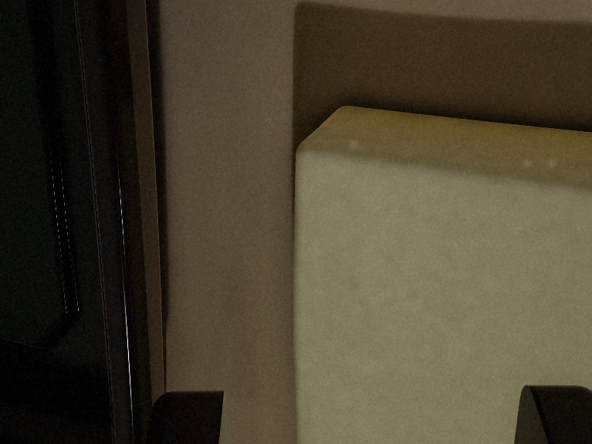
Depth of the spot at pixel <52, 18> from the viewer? Looking through the camera, the spot at pixel <52, 18> is about 18.0 cm away.
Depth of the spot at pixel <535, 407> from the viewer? Looking through the camera, the spot at pixel <535, 407> is about 8.3 cm away.
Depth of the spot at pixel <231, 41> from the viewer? Looking through the camera, the spot at pixel <231, 41> is about 16.9 cm away.
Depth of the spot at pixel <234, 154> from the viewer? Looking through the camera, the spot at pixel <234, 154> is about 18.0 cm away.
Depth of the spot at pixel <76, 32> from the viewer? Looking through the camera, the spot at pixel <76, 32> is about 18.0 cm away.
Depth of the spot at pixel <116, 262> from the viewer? Looking through the camera, the spot at pixel <116, 262> is about 14.4 cm away.
